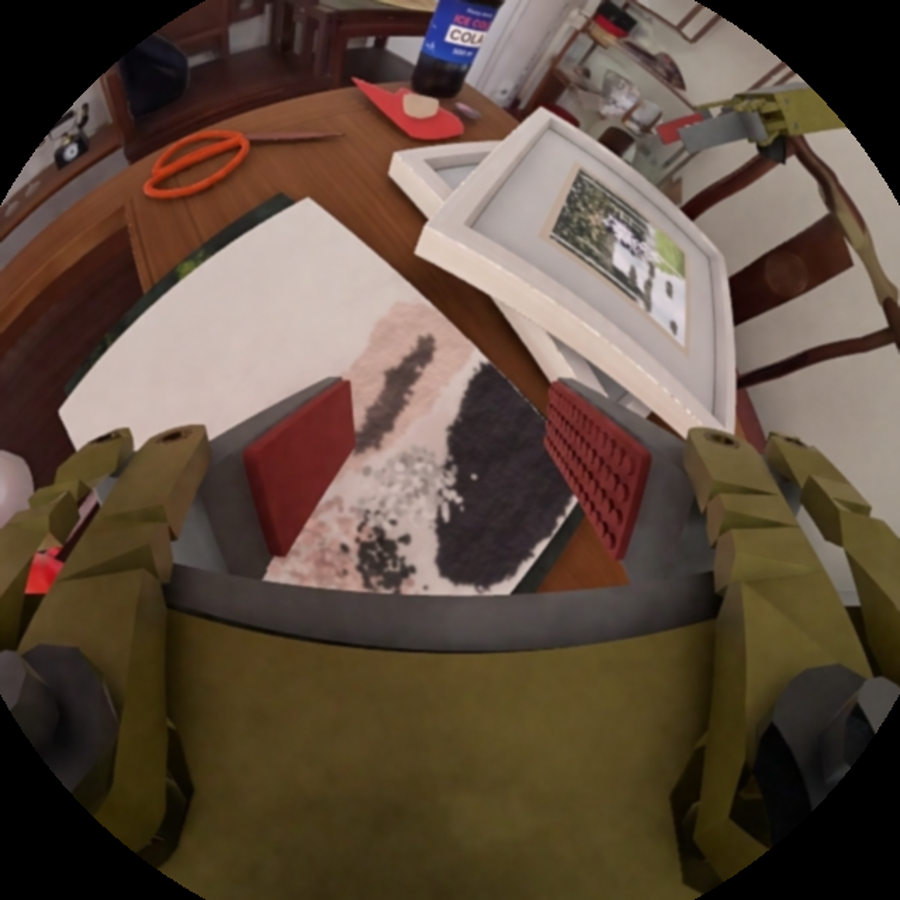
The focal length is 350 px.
Where's the orange scissors relative to the claw, left or right? -> left
Which ways, and how much each, should the gripper shift so its fingertips land on the cola bottle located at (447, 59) in centimetres? -> left by 0.4, then up by 32.6, then forward by 23.9
The gripper should point straight at the small red packet. How far must it move in each in-plane direction in centimetres? -> left by 2.8, then up by 24.7
